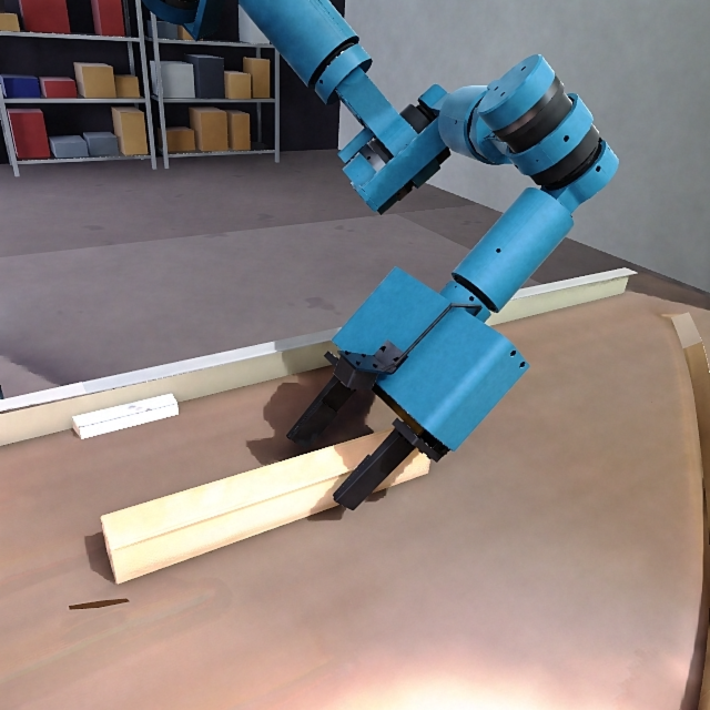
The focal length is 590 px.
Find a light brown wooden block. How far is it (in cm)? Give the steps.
Location: (224, 517)
Opposite edges: (245, 472), (263, 531)
Size in pixels = √((263 - 245)² + (531 - 472)²) = 62 px
Actual size ≈ 4.5 cm
Depth = focal length · actual size / size in pixels = 590 · 4.5 / 62 = 42.8 cm
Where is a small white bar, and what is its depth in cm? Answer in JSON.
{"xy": [156, 407], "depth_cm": 54.8}
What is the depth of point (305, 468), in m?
0.46
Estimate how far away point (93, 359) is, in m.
2.19
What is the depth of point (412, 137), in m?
0.68
